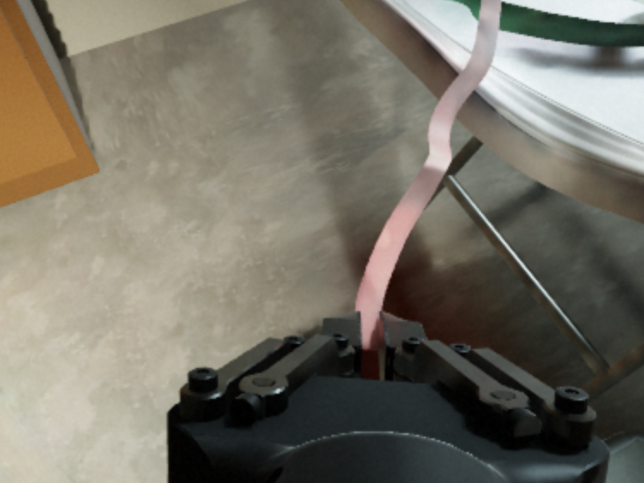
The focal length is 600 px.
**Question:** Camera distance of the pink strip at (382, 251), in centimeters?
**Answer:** about 25.3 cm

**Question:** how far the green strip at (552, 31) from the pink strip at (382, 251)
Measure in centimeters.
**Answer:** about 26.4 cm

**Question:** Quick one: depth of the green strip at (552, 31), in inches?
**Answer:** about 16.6 in

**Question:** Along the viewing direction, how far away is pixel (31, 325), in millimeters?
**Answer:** about 1206 mm

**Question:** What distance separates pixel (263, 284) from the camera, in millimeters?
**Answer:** about 1252 mm

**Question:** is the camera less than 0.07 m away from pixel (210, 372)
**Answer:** nope

